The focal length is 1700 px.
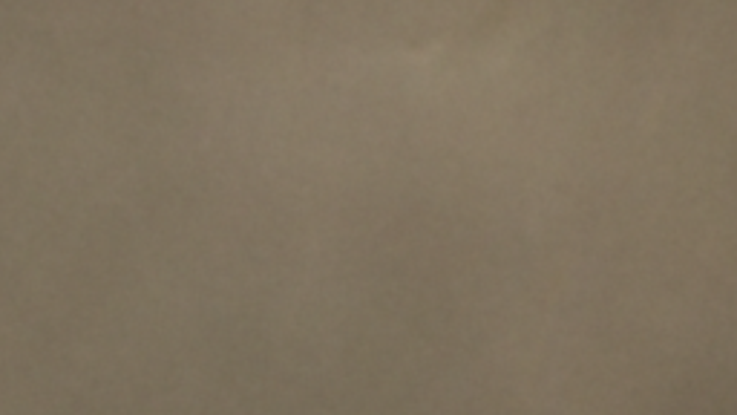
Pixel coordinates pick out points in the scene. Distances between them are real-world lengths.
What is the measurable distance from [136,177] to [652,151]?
0.032m

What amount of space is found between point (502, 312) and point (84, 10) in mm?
32

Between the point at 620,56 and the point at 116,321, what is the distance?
0.036 m

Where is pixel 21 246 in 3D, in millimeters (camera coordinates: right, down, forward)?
(-22, 2, 108)

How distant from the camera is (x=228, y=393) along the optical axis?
11.0 cm

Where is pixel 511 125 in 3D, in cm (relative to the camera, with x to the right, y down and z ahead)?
(0.9, -0.5, 10.3)

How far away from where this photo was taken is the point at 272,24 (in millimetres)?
101

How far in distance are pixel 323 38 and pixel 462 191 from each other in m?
0.013

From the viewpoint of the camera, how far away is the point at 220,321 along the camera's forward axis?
0.356ft

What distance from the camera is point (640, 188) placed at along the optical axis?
0.339 feet

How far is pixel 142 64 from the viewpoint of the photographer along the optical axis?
103 millimetres

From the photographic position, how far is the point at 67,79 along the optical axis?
104 millimetres

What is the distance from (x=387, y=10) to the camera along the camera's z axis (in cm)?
10.1

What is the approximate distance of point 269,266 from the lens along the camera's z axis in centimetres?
10.7

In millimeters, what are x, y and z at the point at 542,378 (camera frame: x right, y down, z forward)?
(11, 11, 108)

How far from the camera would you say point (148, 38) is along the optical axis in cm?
10.2

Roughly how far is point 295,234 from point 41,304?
1.7cm
